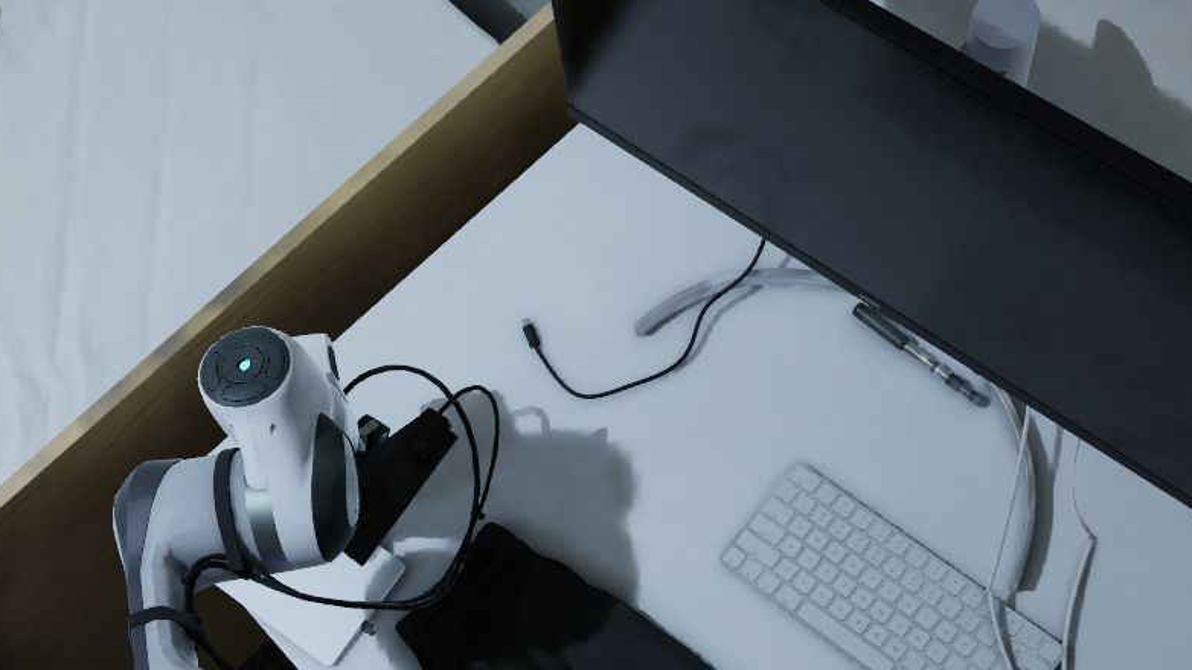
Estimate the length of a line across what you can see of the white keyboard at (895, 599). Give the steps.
True size ~ 11.5 cm
Edge pixels: (850, 660), (930, 552)
Apparent size = sqrt((930 - 850)**2 + (660 - 552)**2) = 134 px
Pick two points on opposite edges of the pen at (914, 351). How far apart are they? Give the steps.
True size ~ 14.2 cm
Edge pixels: (855, 307), (983, 402)
Apparent size = sqrt((983 - 855)**2 + (402 - 307)**2) = 159 px
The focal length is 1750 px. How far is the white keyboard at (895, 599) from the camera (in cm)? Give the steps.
Distance from the camera = focal length * true size / apparent size = 1750 * 11.5 / 134 = 150.2 cm
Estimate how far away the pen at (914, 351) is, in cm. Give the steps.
Distance from the camera = focal length * true size / apparent size = 1750 * 14.2 / 159 = 156.3 cm
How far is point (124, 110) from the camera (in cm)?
213.1
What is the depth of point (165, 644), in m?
1.22
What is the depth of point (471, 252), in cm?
167.7
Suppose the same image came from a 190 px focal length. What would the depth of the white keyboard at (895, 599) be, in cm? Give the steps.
Distance from the camera = focal length * true size / apparent size = 190 * 11.5 / 134 = 16.3 cm
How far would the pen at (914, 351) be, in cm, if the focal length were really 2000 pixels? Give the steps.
Distance from the camera = focal length * true size / apparent size = 2000 * 14.2 / 159 = 178.6 cm
